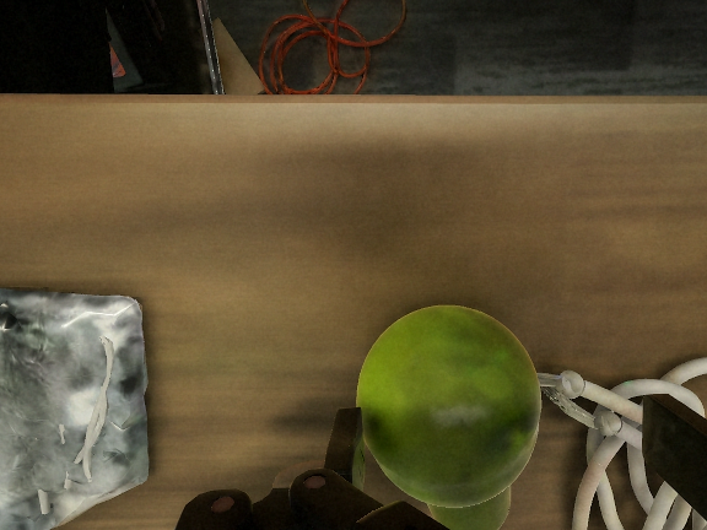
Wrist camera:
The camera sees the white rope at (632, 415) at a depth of 7.2in.
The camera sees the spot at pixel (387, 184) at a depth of 7.1in.
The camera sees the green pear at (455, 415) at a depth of 5.4in.
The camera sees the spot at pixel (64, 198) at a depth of 7.2in.
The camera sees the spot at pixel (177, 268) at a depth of 7.4in.
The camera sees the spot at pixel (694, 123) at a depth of 6.8in.
